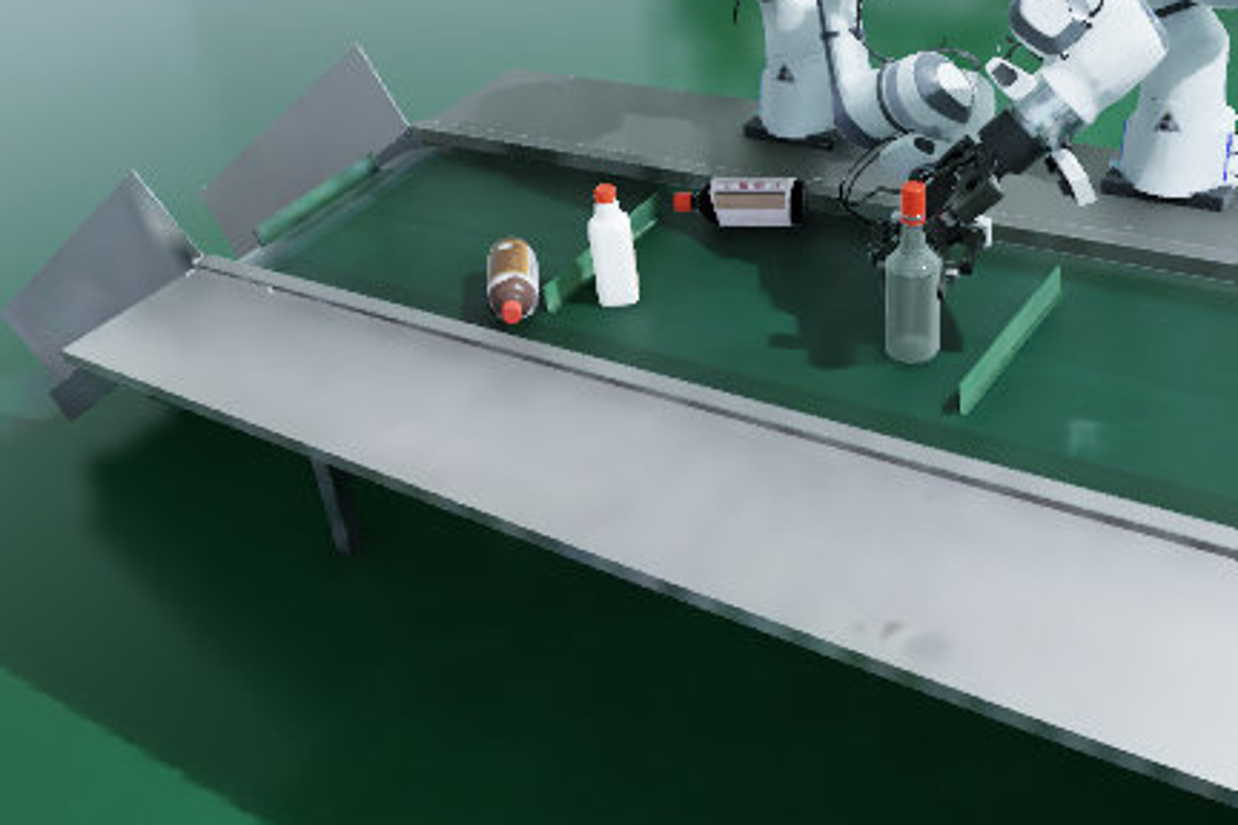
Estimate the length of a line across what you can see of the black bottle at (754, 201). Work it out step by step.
Actual size ~ 18.1 cm
Edge pixels: (691, 201), (807, 201)
Size in pixels = 807 - 691 = 116 px
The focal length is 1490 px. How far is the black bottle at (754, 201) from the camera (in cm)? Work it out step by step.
Distance from the camera = focal length * actual size / size in pixels = 1490 * 18.1 / 116 = 232.5 cm
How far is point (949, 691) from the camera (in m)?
1.478
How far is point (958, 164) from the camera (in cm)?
183.8
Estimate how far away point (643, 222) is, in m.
2.385
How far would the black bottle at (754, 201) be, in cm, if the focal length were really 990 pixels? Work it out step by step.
Distance from the camera = focal length * actual size / size in pixels = 990 * 18.1 / 116 = 154.5 cm
